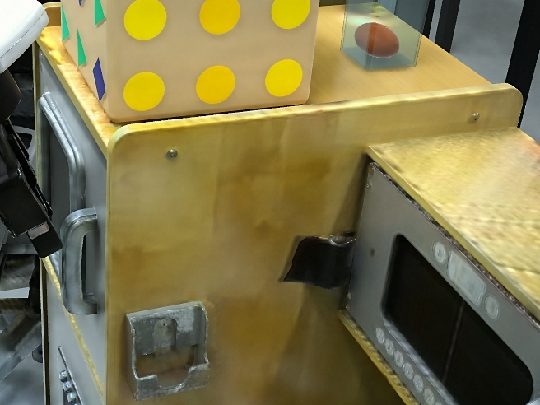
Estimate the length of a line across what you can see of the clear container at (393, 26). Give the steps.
Real size ≈ 7.7 cm
Edges: (343, 21), (422, 30)
Size in the image = √((422 − 343)² + (30 − 21)²) = 80 px
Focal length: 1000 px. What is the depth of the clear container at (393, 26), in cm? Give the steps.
Distance from the camera = focal length × real size / size in the image = 1000 × 7.7 / 80 = 96.2 cm
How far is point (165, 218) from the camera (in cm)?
81.9
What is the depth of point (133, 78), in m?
0.791
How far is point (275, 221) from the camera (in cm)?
86.5
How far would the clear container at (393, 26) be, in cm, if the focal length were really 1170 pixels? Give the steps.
Distance from the camera = focal length × real size / size in the image = 1170 × 7.7 / 80 = 112.6 cm
